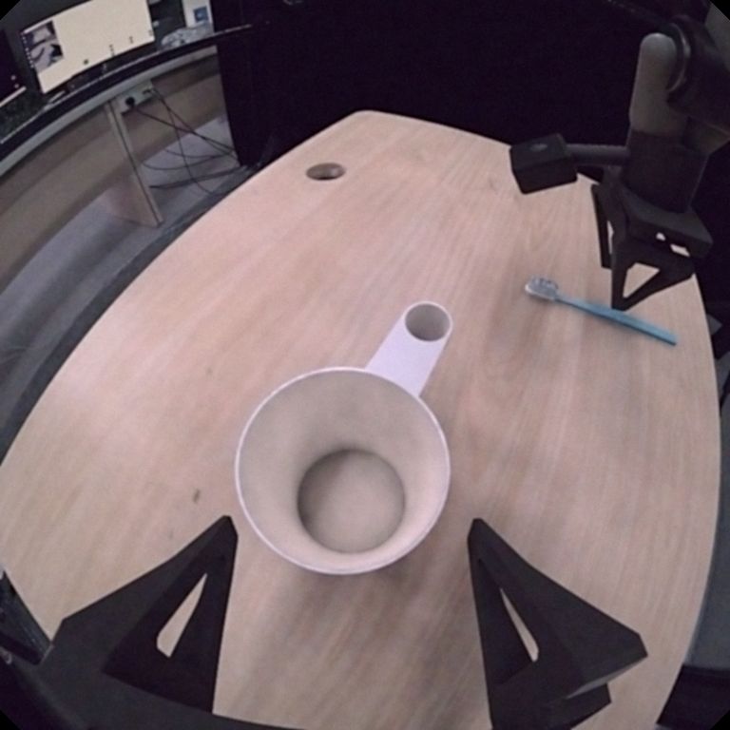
closest to lens, the blue toothbrush @ x=539, y=291 or the white cup @ x=333, y=487	The white cup.
farther one between point x=509, y=37 and point x=470, y=658	Point x=509, y=37.
point x=333, y=728 range from camera	12.1 centimeters.
point x=626, y=496 depth value	18.9 centimeters.
range to point x=206, y=632	8.4 centimeters.
point x=529, y=402 depth estimate	22.8 centimeters.
estimated 3D distance, the blue toothbrush @ x=539, y=291 to the white cup @ x=333, y=487	23.2 centimeters.
